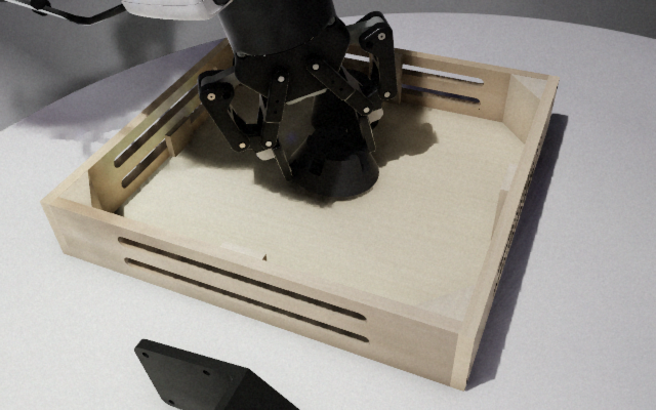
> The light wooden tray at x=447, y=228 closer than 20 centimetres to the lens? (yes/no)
No
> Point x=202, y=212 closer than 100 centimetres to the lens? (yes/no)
Yes
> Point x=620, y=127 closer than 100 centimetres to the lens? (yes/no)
Yes
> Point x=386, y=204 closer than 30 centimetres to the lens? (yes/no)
No
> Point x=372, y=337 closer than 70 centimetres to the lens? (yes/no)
Yes
